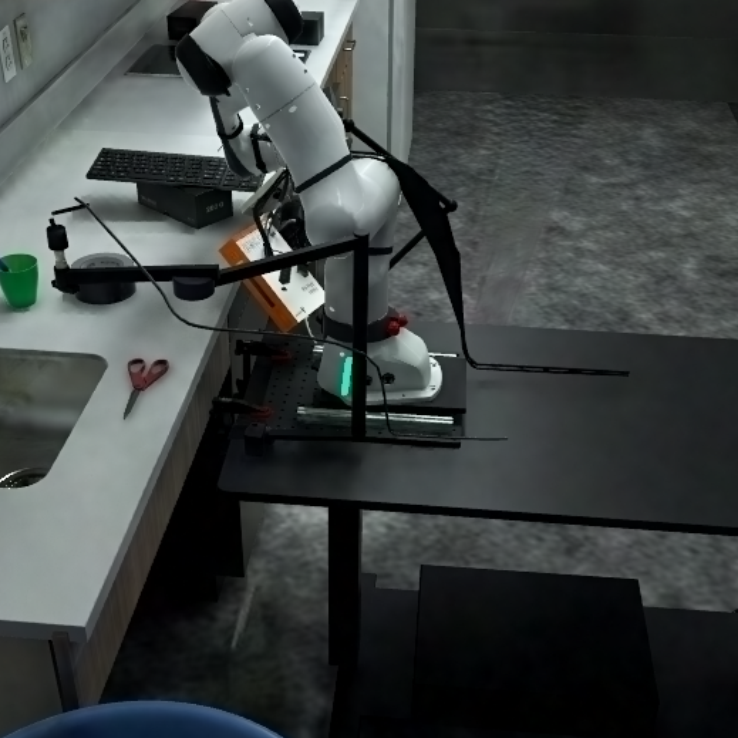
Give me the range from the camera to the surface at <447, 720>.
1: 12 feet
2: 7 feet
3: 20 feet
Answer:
2
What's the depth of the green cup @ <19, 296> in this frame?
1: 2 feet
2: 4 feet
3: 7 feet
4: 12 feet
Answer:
3
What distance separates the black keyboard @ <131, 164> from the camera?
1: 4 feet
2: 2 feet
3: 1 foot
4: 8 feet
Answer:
4
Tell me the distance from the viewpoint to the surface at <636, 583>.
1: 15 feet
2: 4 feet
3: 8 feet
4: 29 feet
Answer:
3
